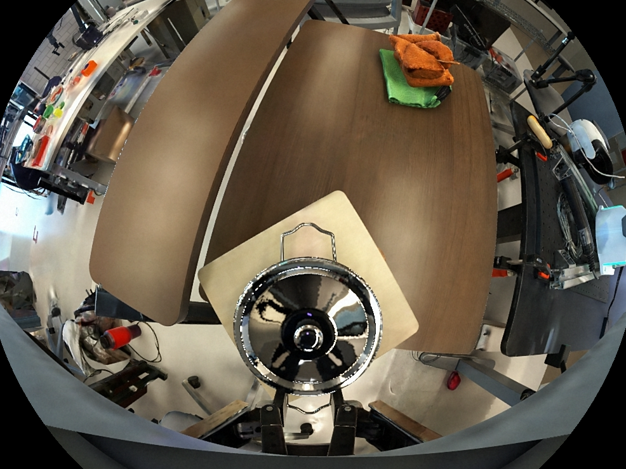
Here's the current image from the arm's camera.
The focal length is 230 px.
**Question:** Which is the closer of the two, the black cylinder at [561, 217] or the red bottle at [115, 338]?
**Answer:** black cylinder

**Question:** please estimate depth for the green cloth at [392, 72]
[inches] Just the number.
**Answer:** 13.1

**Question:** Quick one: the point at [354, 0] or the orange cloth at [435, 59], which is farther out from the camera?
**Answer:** point at [354, 0]

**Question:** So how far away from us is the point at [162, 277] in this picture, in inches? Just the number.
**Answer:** 6.6

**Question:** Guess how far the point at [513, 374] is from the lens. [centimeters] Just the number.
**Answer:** 91.1

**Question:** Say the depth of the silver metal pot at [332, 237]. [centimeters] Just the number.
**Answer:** 15.0

